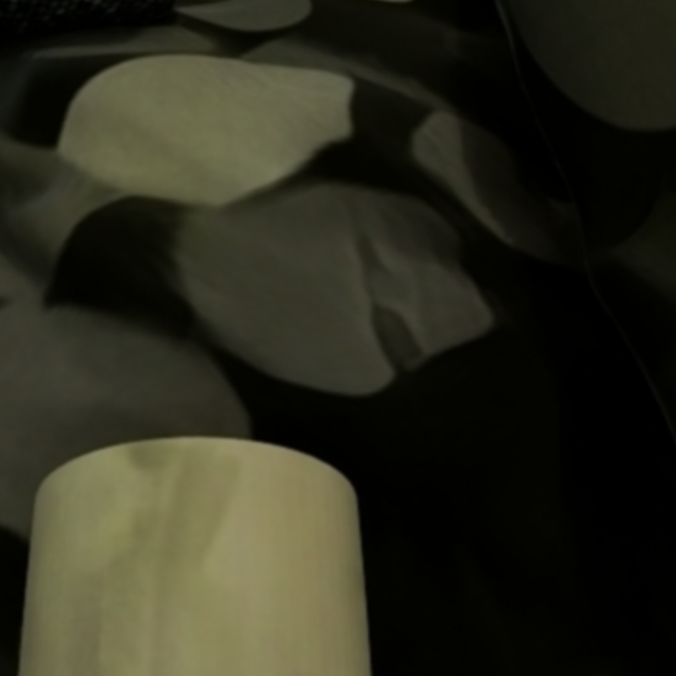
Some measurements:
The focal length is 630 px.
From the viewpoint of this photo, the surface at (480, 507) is 13.8 cm away.
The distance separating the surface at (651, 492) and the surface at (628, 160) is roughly 8.3 cm.
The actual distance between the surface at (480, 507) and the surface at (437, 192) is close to 10.4 cm.
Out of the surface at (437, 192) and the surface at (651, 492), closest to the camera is the surface at (651, 492).
